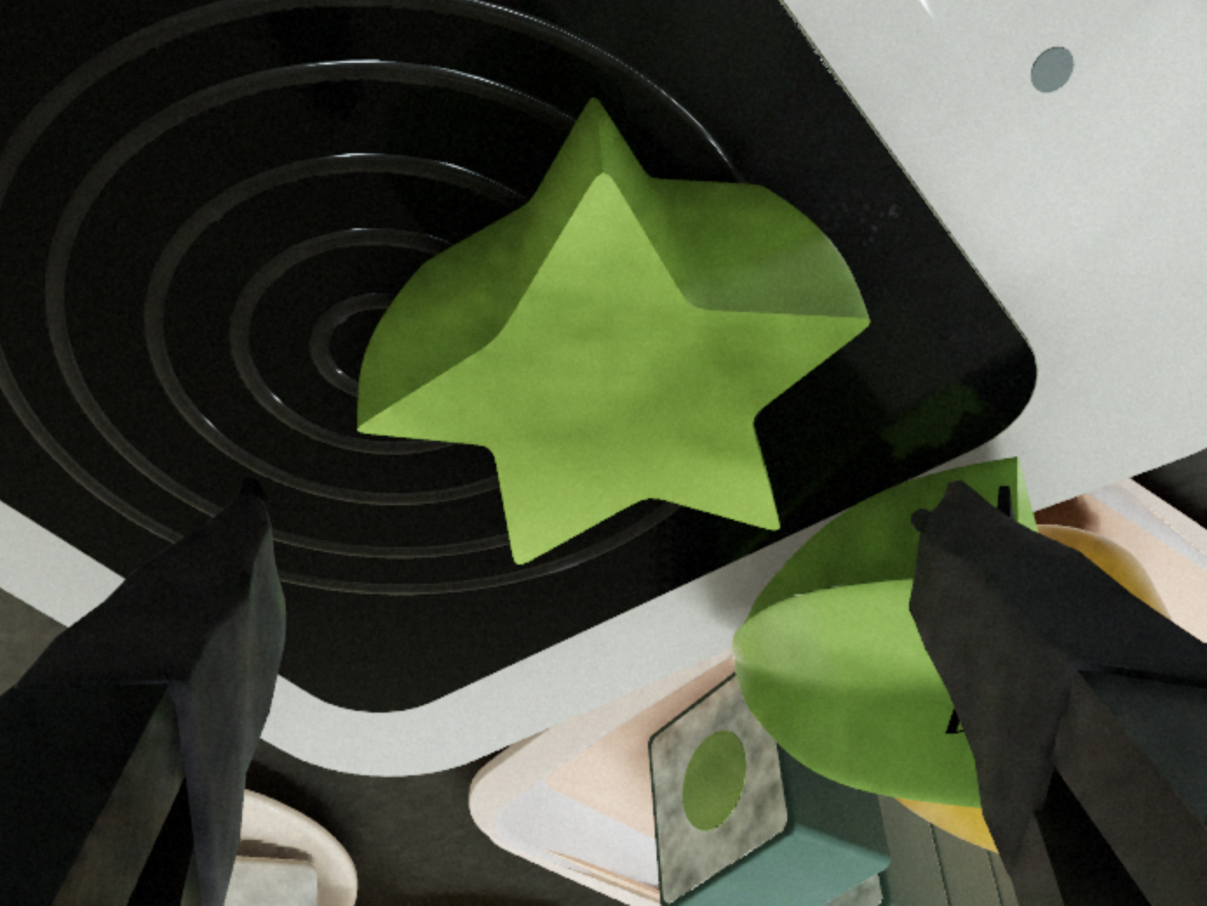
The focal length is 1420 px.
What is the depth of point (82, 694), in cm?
9.5
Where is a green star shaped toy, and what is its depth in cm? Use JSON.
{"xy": [546, 335], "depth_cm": 12.3}
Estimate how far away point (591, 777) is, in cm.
28.6
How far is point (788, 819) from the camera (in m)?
0.231
